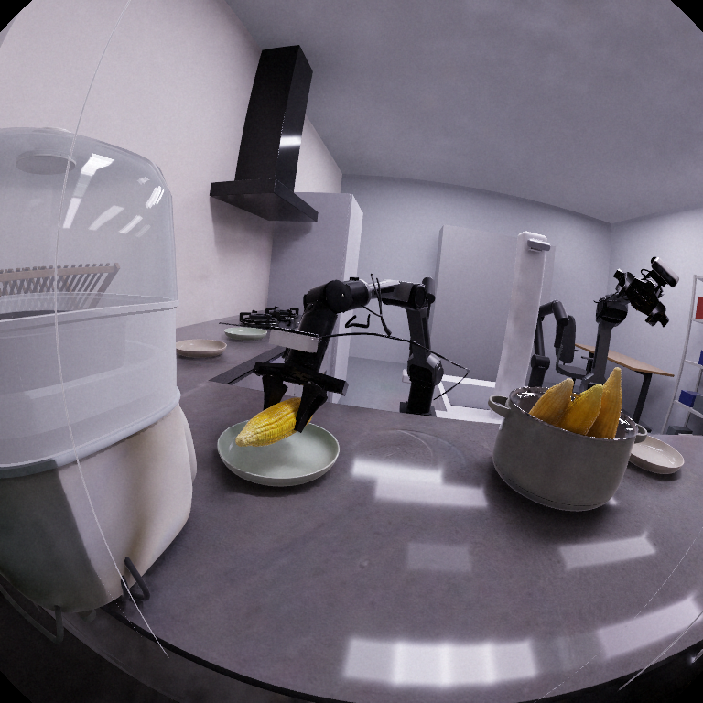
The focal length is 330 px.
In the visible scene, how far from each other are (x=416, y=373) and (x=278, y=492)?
1.972ft

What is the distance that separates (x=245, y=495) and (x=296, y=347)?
21.8 cm

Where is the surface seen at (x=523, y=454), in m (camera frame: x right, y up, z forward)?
(0.253, -0.152, 0.421)

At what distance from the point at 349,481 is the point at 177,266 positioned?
1400 millimetres

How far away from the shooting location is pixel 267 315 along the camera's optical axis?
1768mm

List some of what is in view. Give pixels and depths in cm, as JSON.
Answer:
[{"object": "yellow corn", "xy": [279, 426], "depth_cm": 43.5}, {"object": "cooking pot", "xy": [546, 470], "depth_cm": 38.6}, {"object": "beige plate", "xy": [198, 348], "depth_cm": 112.7}]

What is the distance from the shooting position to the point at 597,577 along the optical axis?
25.1 cm

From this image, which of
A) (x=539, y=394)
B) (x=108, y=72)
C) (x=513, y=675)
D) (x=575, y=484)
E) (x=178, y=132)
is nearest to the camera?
(x=513, y=675)

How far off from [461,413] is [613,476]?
67.1 centimetres

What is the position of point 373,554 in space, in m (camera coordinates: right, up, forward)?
(0.026, -0.231, 0.324)

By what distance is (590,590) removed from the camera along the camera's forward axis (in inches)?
9.18

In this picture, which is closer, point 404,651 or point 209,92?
point 404,651

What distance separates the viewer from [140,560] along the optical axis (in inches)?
7.90

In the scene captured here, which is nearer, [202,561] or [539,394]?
[202,561]

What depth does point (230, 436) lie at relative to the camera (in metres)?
0.523

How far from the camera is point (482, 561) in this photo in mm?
309

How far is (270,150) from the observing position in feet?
5.441

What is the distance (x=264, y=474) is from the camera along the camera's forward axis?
451mm
